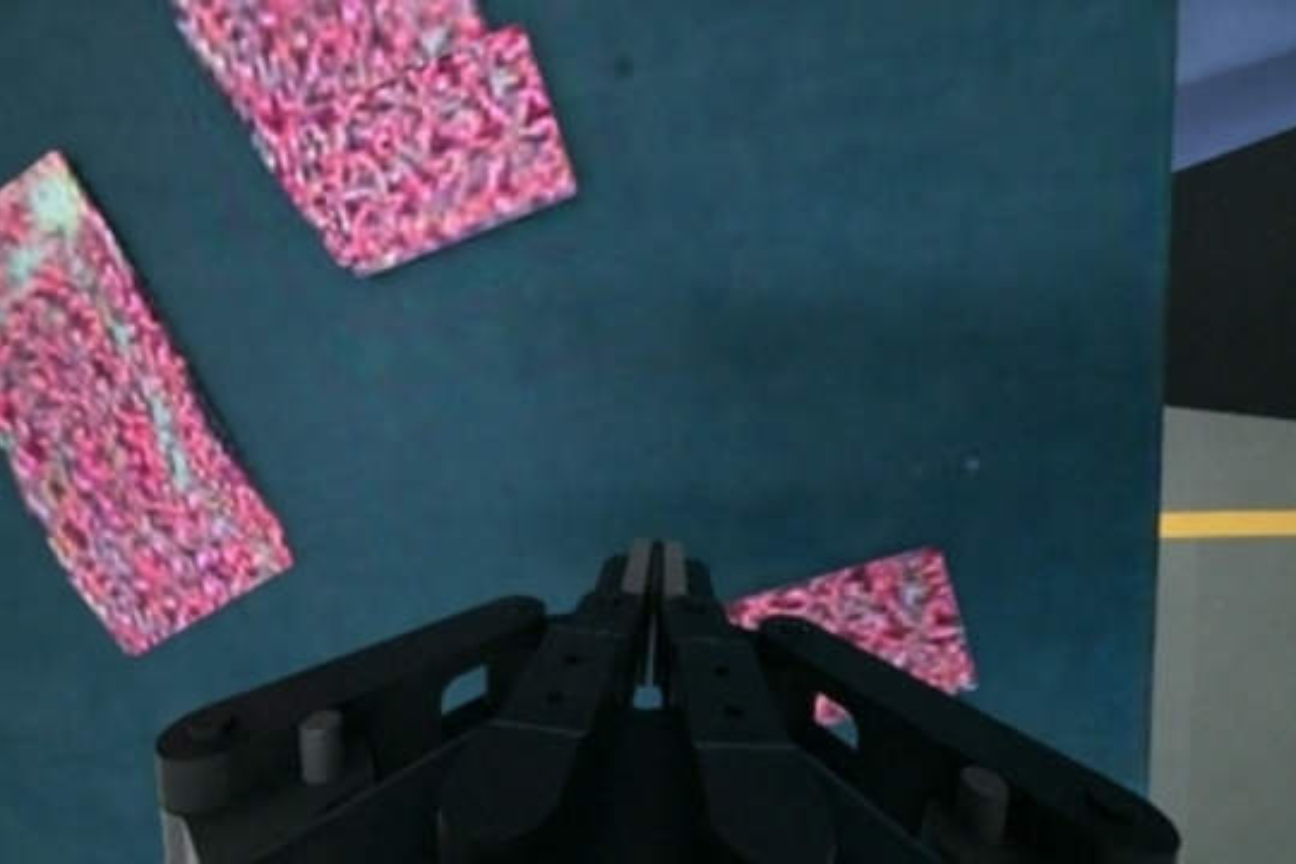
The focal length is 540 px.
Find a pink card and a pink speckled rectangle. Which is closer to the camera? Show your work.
Pink card: pixel (495, 154), depth ≈ 18.6 cm
Pink speckled rectangle: pixel (174, 531), depth ≈ 22.0 cm
Comparison: 18.6 < 22.0
Closer: pink card
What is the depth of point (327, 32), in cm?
18.7
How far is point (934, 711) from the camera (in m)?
0.081
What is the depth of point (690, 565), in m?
0.145
